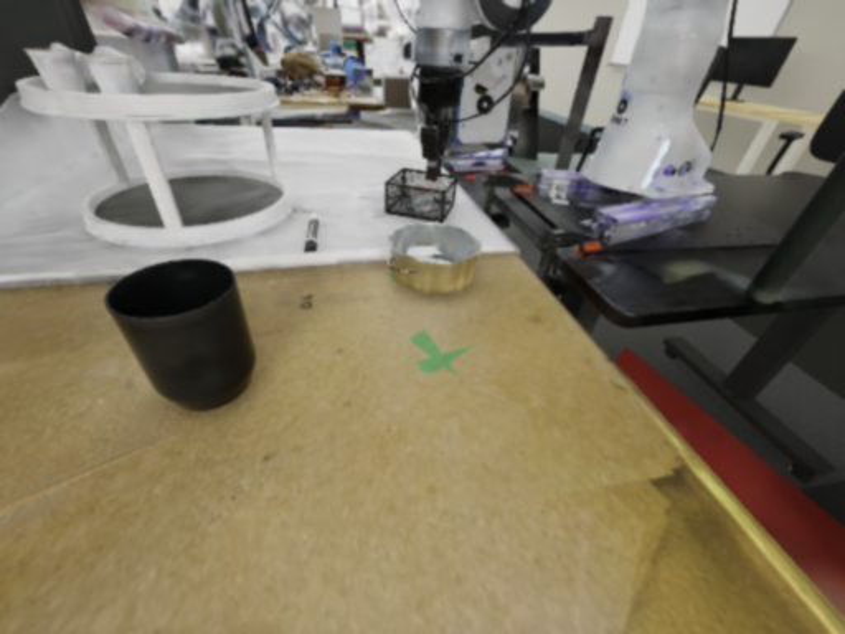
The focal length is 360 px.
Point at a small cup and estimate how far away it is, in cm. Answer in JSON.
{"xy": [53, 63], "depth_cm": 44.4}
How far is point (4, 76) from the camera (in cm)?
75.3
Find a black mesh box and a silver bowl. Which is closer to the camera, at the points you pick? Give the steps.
Black mesh box: at (444, 193), depth ≈ 61.8 cm
Silver bowl: at (438, 271), depth ≈ 43.7 cm
Depths: 43.7 < 61.8
Closer: silver bowl
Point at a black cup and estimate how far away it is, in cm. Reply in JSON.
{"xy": [193, 349], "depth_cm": 25.7}
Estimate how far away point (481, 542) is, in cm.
23.8
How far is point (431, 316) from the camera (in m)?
0.43
